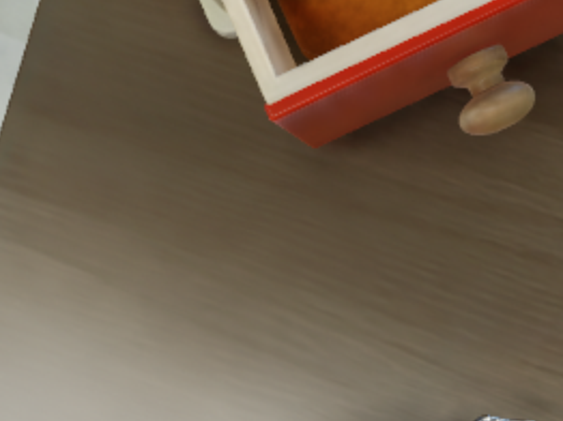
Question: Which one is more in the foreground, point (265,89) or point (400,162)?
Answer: Point (265,89)

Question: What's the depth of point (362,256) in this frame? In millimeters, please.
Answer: 386 mm

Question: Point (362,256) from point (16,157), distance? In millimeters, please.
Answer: 130 mm

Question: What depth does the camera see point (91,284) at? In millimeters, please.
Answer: 401 mm

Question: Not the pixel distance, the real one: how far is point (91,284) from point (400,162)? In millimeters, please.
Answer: 118 mm

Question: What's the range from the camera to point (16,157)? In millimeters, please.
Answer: 408 mm

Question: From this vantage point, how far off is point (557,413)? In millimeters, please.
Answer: 371 mm

